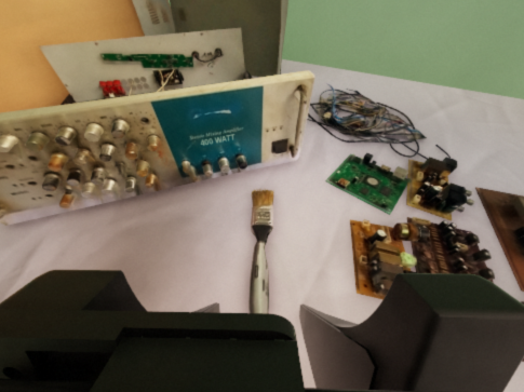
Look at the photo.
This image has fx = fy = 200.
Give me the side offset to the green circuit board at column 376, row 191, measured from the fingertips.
17.9 cm right
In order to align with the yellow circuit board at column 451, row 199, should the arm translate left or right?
Right
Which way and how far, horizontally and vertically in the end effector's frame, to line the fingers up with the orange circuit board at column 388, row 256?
14.0 cm right; 1.6 cm down
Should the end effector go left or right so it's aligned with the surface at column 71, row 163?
Left
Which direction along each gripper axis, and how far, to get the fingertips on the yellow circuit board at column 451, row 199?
25.3 cm right; 2.5 cm up; 14.8 cm forward
